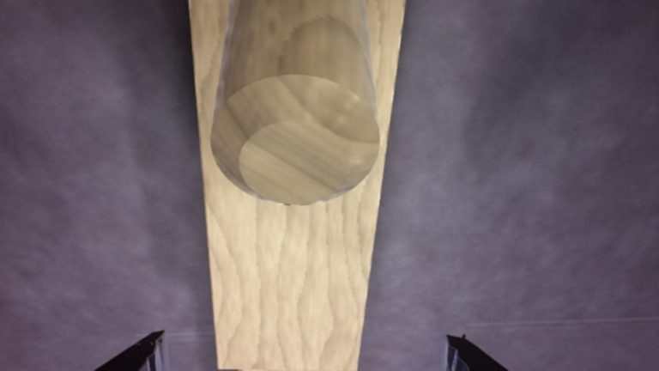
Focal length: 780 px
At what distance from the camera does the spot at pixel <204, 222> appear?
It's roughly 163 mm from the lens.
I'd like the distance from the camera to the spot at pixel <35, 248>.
Roughly 167 mm from the viewpoint.
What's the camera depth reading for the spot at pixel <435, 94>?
Depth: 141 mm.
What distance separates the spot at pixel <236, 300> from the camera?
Estimated at 151 mm.
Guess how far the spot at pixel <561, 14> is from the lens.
Approximately 131 mm.
